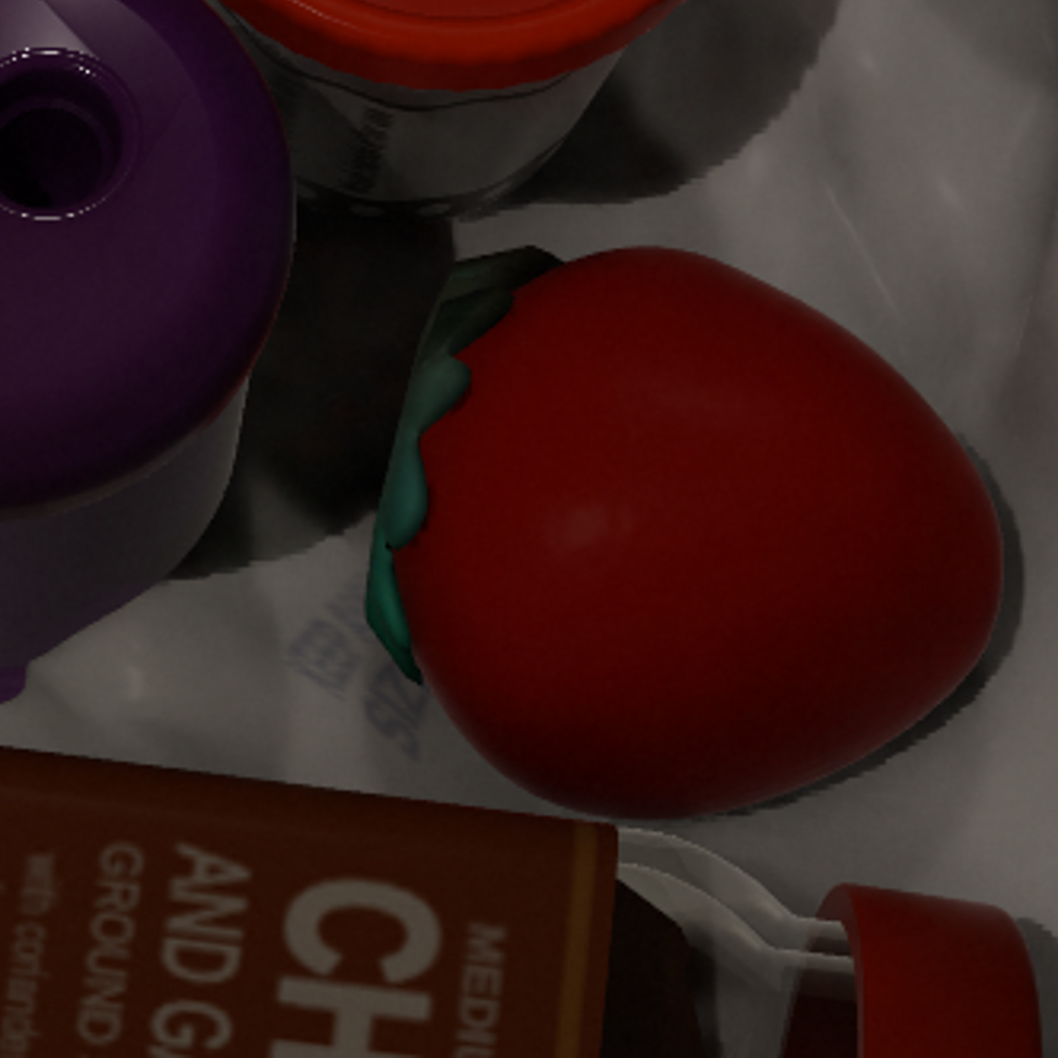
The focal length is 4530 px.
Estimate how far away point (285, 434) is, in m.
0.383
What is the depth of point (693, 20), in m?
0.407
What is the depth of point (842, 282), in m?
0.401
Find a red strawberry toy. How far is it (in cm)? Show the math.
Pixel: (613, 482)
Opposite edges: (389, 470), (993, 621)
Span in the image = √((993 − 389)² + (621 − 470)²) = 623 px
Physical span ≈ 5.1 cm
Distance = focal length × physical span ÷ span in the image = 4530 × 5.1 ÷ 623 = 37.1 cm
